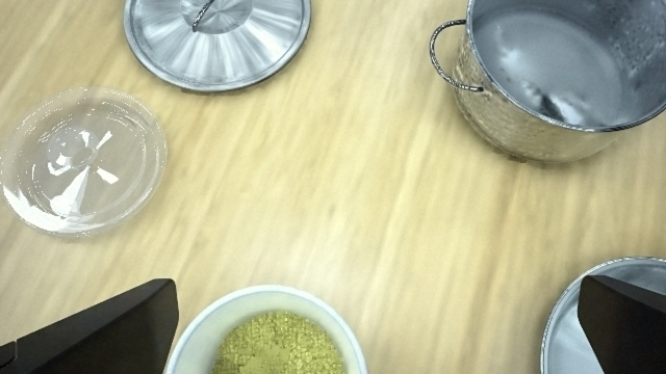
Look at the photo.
Q1. what's the real distance the clear lid @ (84, 149) to point (198, 201)
Give it in inches.
A1. 2.6 in

Q2. Work out how far point (610, 123) is from the camera's viewpoint. Give it in inches.
A2. 12.2 in

Q3. What distance separates point (578, 221) from point (610, 123) (inches)?
A3. 2.7 in

Q4. Estimate the true distance between point (585, 260) and point (410, 318). Give it in inches.
A4. 4.2 in

